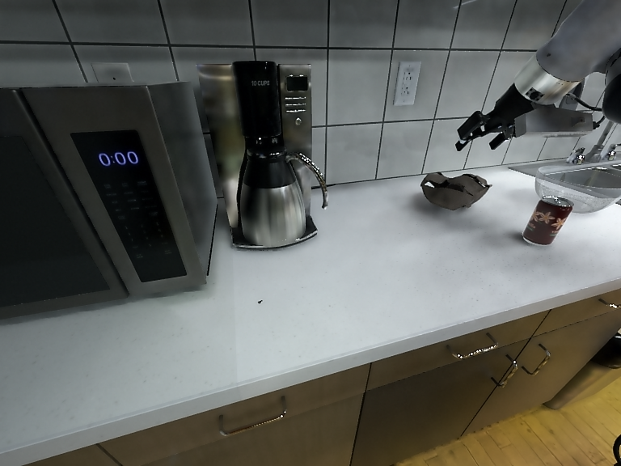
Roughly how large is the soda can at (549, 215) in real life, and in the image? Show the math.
True span ≈ 11.5 cm
Edge pixels: (535, 245), (559, 197)
Span in the image = √((559 - 535)² + (245 - 197)²) = 54 px
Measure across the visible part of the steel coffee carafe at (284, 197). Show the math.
True span ≈ 21.1 cm
Edge pixels: (284, 146), (284, 245)
Span in the image = 245 - 146 = 99 px
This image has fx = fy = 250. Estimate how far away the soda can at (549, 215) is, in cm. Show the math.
Distance from the camera = focal length · true span / span in the image = 250 · 11.5 / 54 = 53.2 cm
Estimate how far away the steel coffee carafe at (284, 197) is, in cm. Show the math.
Distance from the camera = focal length · true span / span in the image = 250 · 21.1 / 99 = 53.3 cm
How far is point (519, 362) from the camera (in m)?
0.670
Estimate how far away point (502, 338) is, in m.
0.562
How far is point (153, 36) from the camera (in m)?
0.592
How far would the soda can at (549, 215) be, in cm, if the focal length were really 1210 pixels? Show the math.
Distance from the camera = focal length · true span / span in the image = 1210 · 11.5 / 54 = 257.7 cm
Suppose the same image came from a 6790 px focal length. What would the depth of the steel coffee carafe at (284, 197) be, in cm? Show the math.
Distance from the camera = focal length · true span / span in the image = 6790 · 21.1 / 99 = 1447.2 cm
